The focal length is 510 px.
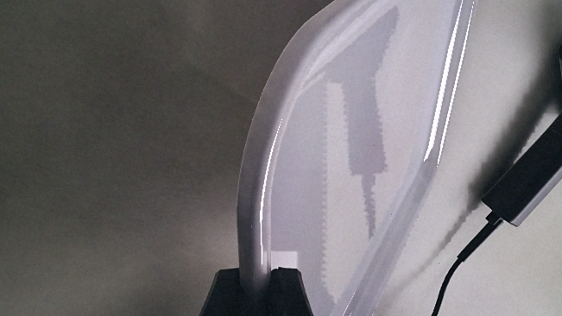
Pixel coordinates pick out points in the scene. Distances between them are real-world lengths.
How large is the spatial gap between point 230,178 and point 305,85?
15.0 centimetres

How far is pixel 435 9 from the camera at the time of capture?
0.247m

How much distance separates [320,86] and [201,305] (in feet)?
0.689

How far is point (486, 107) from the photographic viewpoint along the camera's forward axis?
0.383 metres

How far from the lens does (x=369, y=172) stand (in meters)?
0.217

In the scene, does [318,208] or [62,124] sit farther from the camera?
[62,124]

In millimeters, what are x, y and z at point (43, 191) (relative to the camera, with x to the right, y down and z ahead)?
(-99, 14, 211)

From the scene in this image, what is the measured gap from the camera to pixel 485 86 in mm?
368

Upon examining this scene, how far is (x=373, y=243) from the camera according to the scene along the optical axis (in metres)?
0.275

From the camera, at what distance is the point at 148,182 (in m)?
0.239

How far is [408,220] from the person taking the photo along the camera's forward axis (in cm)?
32.9

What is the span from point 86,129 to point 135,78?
0.095 feet

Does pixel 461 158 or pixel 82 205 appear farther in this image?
pixel 461 158

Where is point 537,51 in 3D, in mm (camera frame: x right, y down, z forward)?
(192, -80, 385)

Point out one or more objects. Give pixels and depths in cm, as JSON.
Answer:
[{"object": "black scanner cable", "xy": [465, 253], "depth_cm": 45.4}, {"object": "black barcode scanner", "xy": [531, 167], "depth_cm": 42.4}]

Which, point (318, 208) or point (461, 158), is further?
point (461, 158)

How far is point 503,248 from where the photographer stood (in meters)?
0.546

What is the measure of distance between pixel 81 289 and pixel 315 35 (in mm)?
202
